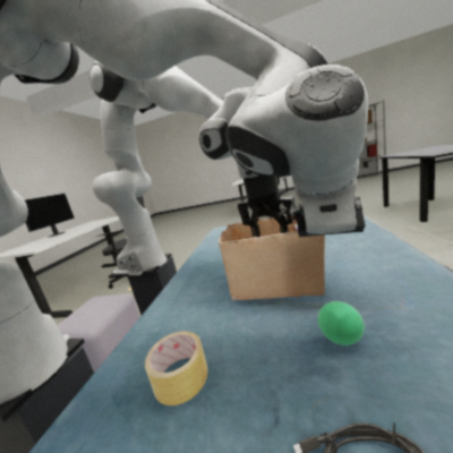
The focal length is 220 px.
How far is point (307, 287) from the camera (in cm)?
48.9
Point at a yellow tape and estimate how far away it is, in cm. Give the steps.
Position in the image: (181, 382)
Edge pixels: (148, 378), (204, 359)
Apparent span = √((204 - 148)² + (378 - 359)²) = 59 px
Actual span ≈ 8.7 cm
Distance = focal length × actual span / apparent span = 220 × 8.7 / 59 = 32.4 cm
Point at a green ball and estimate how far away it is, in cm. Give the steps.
Position in the image: (347, 322)
Edge pixels: (326, 337), (355, 309)
Apparent span = √((355 - 326)² + (337 - 309)²) = 40 px
Actual span ≈ 6.3 cm
Distance = focal length × actual span / apparent span = 220 × 6.3 / 40 = 34.6 cm
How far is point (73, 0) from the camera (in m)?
0.26
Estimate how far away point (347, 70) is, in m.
0.21
